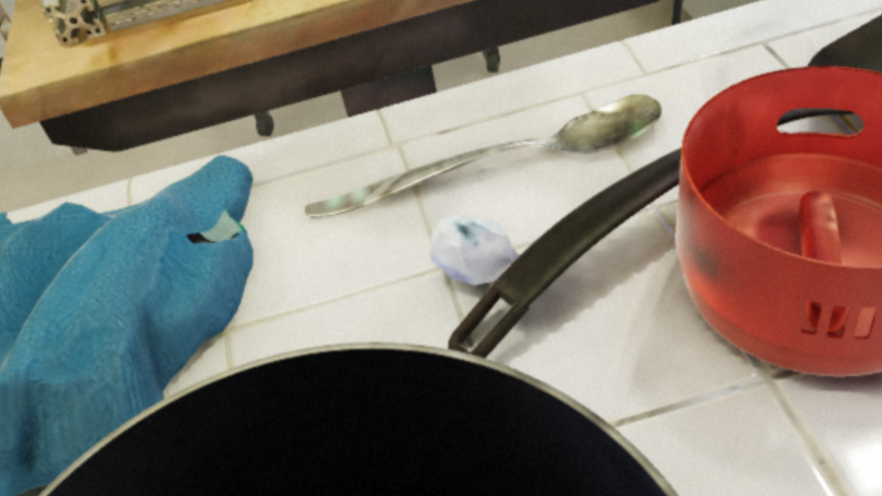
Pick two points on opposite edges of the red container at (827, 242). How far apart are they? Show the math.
Physical size ~ 13.7 cm
Endpoints: (827, 66), (827, 376)
Apparent size = 376 - 66 = 310 px
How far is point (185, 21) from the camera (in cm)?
75.1
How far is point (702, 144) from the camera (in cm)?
41.2
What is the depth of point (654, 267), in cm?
43.4
